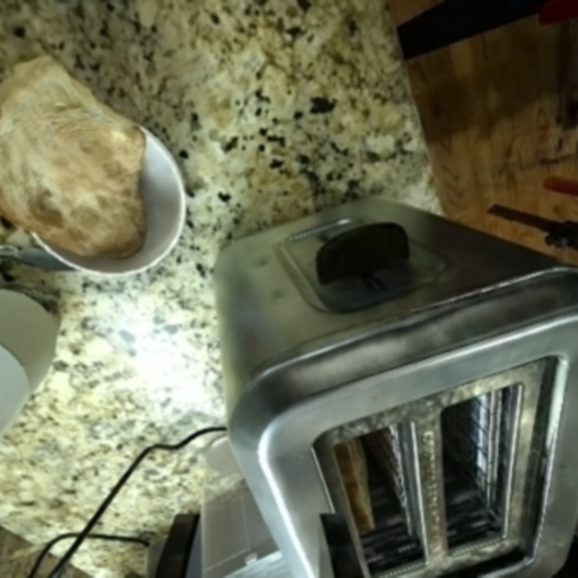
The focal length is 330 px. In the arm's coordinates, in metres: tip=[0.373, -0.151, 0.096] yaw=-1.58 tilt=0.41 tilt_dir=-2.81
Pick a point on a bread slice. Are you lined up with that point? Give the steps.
Bread slice: pixel (39, 131)
Going straight down, the gripper lands at: (243, 421)
Error right in the image ~ -0.098 m
Error up in the image ~ 0.108 m
Image right, in the arm's axes = (cos(yaw), sin(yaw)) = (cos(-1.58), sin(-1.58)) = (-0.009, -1.000)
Image up, in the arm's axes = (-sin(yaw), cos(yaw)) = (1.000, -0.009)
Move = error right * image right + error up * image up = -0.098 * (-0.009, -1.000) + 0.108 * (1.000, -0.009) = (0.109, 0.097) m
New position = tip + move = (0.373, -0.151) + (0.109, 0.097) = (0.482, -0.054) m
Length of the move = sqrt(0.109**2 + 0.097**2) = 0.146 m
Lined up (within 0.02 m)? 0.146 >= 0.02, so no
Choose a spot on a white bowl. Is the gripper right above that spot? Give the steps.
White bowl: pixel (154, 193)
Going straight down, the gripper lands at: (243, 421)
Error right in the image ~ -0.052 m
Error up in the image ~ 0.063 m
Image right, in the arm's axes = (cos(yaw), sin(yaw)) = (cos(-1.58), sin(-1.58)) = (-0.009, -1.000)
Image up, in the arm's axes = (-sin(yaw), cos(yaw)) = (1.000, -0.009)
Move = error right * image right + error up * image up = -0.052 * (-0.009, -1.000) + 0.063 * (1.000, -0.009) = (0.063, 0.051) m
New position = tip + move = (0.373, -0.151) + (0.063, 0.051) = (0.436, -0.100) m
Length of the move = sqrt(0.063**2 + 0.051**2) = 0.081 m
Lined up (within 0.02 m)? 0.081 >= 0.02, so no
